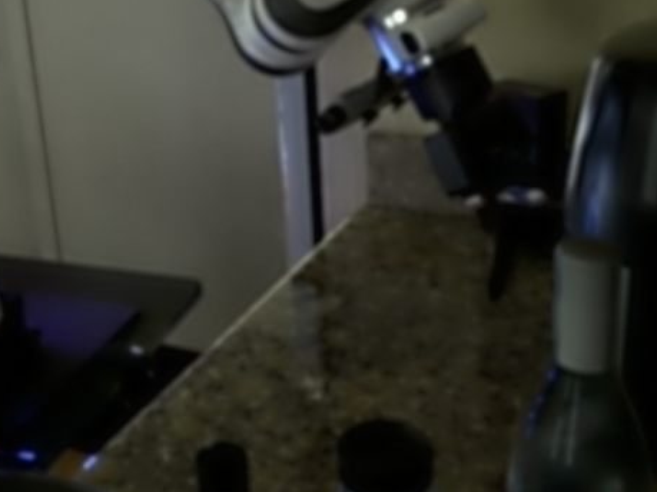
<question>Check which of pixel 471,444 and pixel 67,464 is farther from the camera.
a: pixel 67,464 b: pixel 471,444</question>
<answer>a</answer>
<question>Where along the depth axis is pixel 448,206, counting from the camera?
a: 1308mm b: 737mm</question>
<answer>a</answer>
<question>does the camera sit more than 2000mm from pixel 471,136
a: No b: Yes</question>
<answer>a</answer>
<question>Determine whether pixel 126,220 or pixel 32,452 is closer to the camera.
a: pixel 32,452 b: pixel 126,220</question>
<answer>a</answer>
<question>Estimate depth: pixel 392,332.
a: 1019mm b: 604mm</question>
<answer>a</answer>
<question>Next, the distance between pixel 471,136 and pixel 126,220.
a: 1986mm b: 1262mm</question>
<answer>a</answer>
<question>Measure how far pixel 392,332 and pixel 32,452 are from each other.
a: 220mm b: 429mm</question>
<answer>b</answer>
